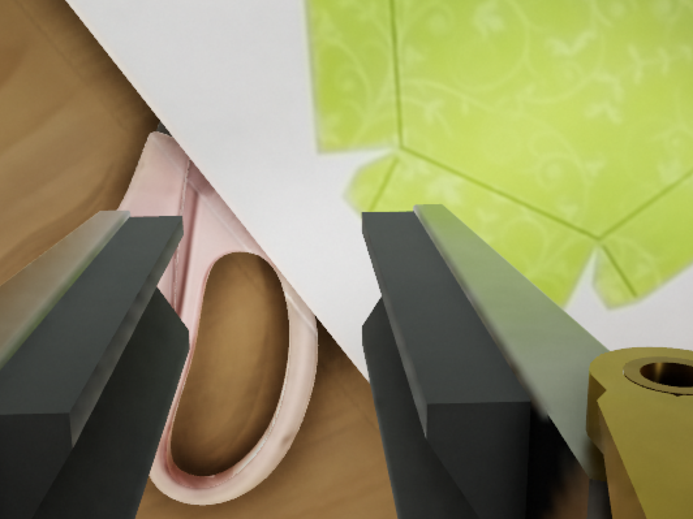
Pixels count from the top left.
- Does the gap between the lens and pixel (310, 514) exceed 0.5 meters?
= No
- Distance of pixel (351, 18) from the lens, in metres? Roughly is fine. Just the number.
= 0.21
- Quick one: pixel (100, 212) or pixel (248, 31), which is farther out from the camera?
= pixel (248, 31)
- How far back from the lens is pixel (136, 103), in metres? Roughly is fine. Just the number.
= 0.22
